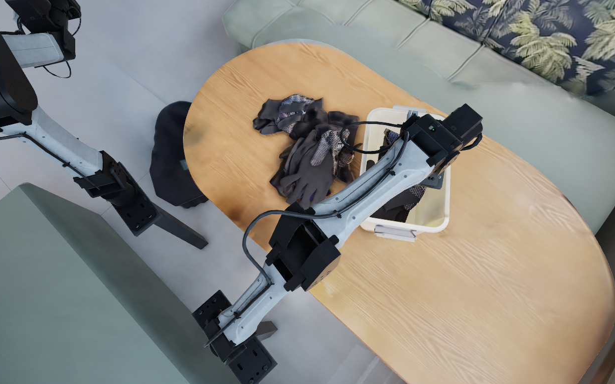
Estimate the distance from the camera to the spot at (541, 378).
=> Roughly 676 mm from the viewpoint.
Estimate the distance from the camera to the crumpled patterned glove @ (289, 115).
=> Roughly 896 mm from the viewpoint.
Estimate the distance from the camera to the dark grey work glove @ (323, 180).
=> Roughly 794 mm from the viewpoint.
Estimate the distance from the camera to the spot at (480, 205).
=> Roughly 812 mm from the viewpoint.
